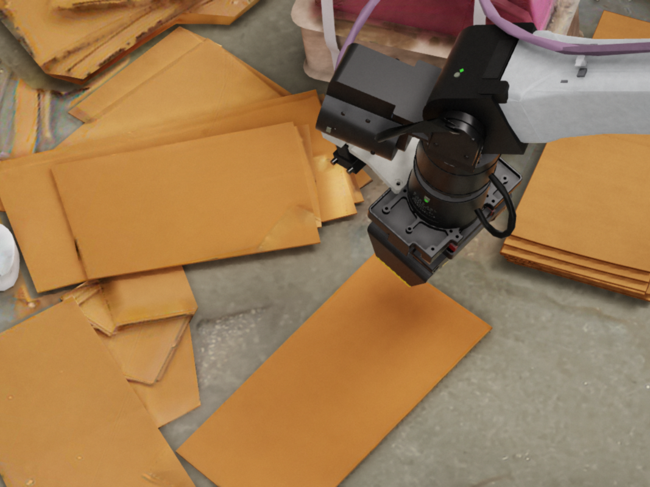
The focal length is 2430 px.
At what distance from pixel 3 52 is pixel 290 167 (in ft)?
0.986

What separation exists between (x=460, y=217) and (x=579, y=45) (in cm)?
22.5

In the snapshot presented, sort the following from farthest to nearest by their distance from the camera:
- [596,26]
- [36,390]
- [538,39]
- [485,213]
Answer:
[596,26] > [36,390] > [485,213] > [538,39]

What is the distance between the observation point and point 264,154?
2.015 metres

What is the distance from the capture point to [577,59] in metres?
1.561

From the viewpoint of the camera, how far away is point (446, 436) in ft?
6.091

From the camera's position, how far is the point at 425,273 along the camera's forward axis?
1.787 meters

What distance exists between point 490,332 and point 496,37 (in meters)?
0.353

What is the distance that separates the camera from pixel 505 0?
193.8 cm

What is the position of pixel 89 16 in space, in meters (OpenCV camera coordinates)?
(-0.204, -0.197, 2.098)

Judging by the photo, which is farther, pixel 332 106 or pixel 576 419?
pixel 576 419

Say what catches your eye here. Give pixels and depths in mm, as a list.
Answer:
- brown sheet (304, 412): 1878 mm
- loose long sheet (30, 411): 1906 mm

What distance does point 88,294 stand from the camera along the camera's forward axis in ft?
6.447

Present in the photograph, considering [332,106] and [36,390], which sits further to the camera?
[36,390]

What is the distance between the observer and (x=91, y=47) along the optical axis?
2.086 m

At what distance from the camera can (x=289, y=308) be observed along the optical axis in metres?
1.940

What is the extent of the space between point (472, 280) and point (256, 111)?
252 mm

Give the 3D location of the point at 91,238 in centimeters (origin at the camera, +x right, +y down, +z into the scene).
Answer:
(-19.1, -0.4, 198.6)
